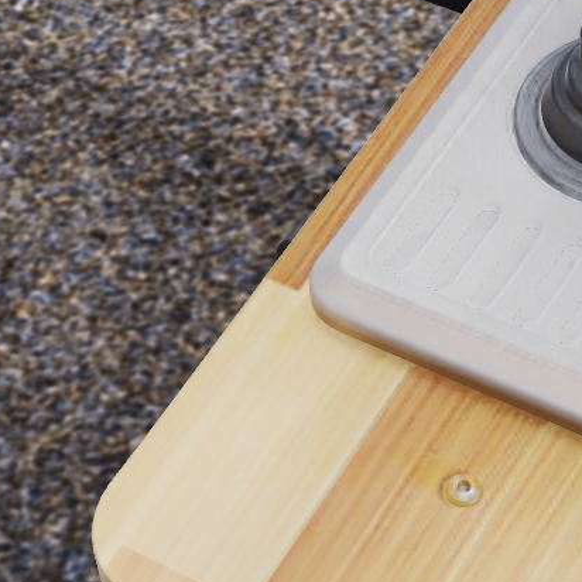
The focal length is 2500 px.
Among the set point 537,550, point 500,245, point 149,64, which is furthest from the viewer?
point 149,64

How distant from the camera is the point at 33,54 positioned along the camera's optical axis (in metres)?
1.307

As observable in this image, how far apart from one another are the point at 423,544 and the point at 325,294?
0.192ft

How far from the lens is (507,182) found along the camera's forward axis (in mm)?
511

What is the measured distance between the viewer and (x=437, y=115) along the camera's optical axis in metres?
0.527

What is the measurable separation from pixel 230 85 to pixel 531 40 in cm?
75.4

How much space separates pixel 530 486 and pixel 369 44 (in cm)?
83.2

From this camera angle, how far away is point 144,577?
472 mm

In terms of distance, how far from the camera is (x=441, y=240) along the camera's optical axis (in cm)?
50.2

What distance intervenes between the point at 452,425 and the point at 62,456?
670 millimetres

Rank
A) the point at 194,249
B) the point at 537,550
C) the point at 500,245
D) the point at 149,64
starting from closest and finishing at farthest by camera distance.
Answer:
1. the point at 537,550
2. the point at 500,245
3. the point at 194,249
4. the point at 149,64

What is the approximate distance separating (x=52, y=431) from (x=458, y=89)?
0.649m

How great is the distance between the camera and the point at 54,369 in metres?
1.176

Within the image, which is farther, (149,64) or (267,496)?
(149,64)

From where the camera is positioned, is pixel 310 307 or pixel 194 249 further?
pixel 194 249

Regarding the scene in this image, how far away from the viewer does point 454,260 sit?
499 millimetres

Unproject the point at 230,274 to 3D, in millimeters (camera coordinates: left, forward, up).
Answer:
(29, 1204, 8)

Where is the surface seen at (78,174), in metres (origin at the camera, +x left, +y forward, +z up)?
(0.106, 1.252, 0.058)

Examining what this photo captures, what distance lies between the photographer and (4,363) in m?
1.180

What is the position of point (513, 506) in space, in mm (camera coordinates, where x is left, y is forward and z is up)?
(-42, 476, -41)

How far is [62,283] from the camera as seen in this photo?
120.8 cm

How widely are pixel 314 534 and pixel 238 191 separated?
0.768m

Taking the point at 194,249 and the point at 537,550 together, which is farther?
the point at 194,249
